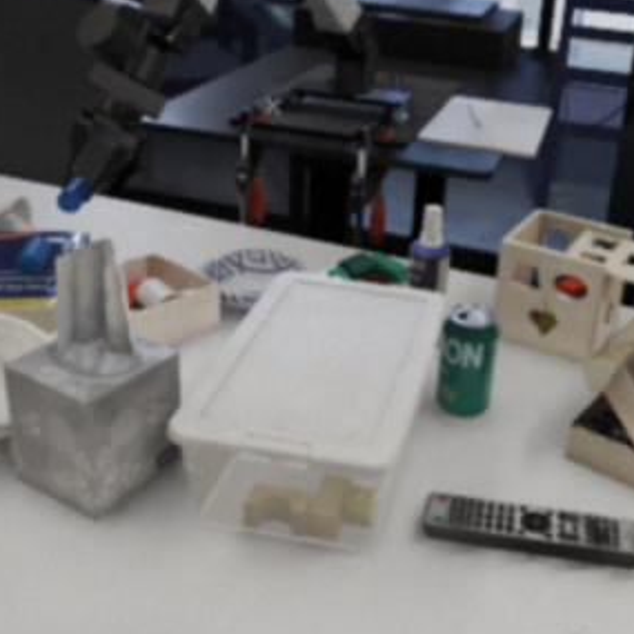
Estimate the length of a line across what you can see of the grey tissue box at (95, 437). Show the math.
True size ≈ 13.7 cm
Opposite edges: (91, 371), (100, 517)
Size in pixels = √((100 - 91)² + (517 - 371)²) = 146 px
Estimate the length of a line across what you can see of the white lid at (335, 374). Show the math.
True size ≈ 20.3 cm
Opposite edges: (218, 355), (422, 389)
Size in pixels = √((422 - 218)² + (389 - 355)²) = 207 px
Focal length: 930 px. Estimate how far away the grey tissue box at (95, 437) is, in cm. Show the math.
Distance from the camera = focal length · true size / size in pixels = 930 · 13.7 / 146 = 87.3 cm
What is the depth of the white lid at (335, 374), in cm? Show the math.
Distance from the camera = focal length · true size / size in pixels = 930 · 20.3 / 207 = 91.2 cm
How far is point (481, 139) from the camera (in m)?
1.550
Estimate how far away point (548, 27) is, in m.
2.156
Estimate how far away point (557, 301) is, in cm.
118.7
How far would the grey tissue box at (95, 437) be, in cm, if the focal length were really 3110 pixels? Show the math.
Distance from the camera = focal length · true size / size in pixels = 3110 · 13.7 / 146 = 291.8 cm
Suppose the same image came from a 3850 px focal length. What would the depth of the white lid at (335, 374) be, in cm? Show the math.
Distance from the camera = focal length · true size / size in pixels = 3850 · 20.3 / 207 = 377.6 cm
